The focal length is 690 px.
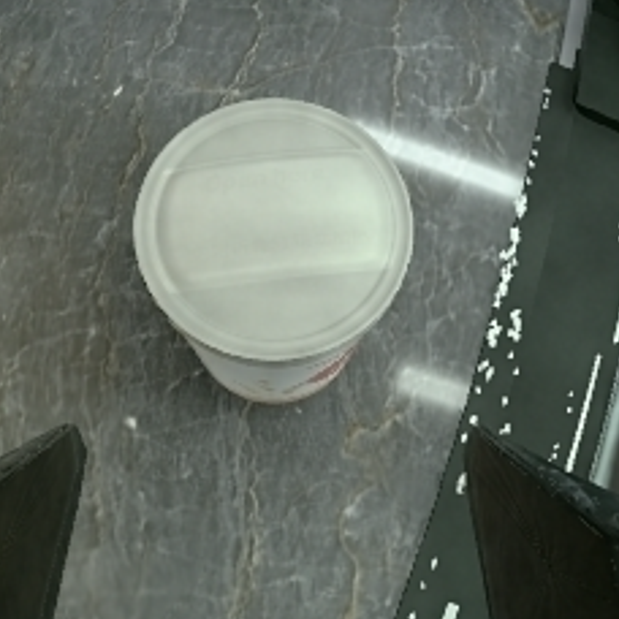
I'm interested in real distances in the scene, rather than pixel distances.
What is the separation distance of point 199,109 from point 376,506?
0.185 metres

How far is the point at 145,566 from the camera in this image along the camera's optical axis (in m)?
0.252

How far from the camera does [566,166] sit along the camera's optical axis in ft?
0.970

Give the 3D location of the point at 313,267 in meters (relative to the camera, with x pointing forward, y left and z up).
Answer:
(0.155, -0.001, 0.009)

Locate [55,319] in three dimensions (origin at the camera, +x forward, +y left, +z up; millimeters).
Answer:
(272, 105, -3)

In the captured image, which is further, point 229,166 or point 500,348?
point 500,348

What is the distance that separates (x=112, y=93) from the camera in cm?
29.7

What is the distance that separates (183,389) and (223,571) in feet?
0.242

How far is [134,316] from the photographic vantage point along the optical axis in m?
0.274

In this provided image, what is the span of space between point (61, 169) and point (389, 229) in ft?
0.608

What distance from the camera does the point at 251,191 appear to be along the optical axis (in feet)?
0.515

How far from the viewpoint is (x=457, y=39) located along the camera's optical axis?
31.2cm

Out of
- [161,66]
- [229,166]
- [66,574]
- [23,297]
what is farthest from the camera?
[161,66]

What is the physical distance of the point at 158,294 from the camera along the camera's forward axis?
0.154 meters

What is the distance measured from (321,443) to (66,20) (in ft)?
0.770

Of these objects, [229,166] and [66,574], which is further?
[66,574]

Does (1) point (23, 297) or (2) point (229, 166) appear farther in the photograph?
(1) point (23, 297)

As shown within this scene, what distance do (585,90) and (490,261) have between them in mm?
98

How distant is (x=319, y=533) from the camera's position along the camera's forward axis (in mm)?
258

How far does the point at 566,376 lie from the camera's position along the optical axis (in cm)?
27.4

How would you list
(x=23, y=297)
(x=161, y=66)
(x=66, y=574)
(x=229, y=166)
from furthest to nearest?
(x=161, y=66) > (x=23, y=297) > (x=66, y=574) > (x=229, y=166)

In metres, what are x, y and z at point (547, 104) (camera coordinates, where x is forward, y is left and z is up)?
(0.302, -0.111, 0.097)

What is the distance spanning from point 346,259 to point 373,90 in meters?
0.172
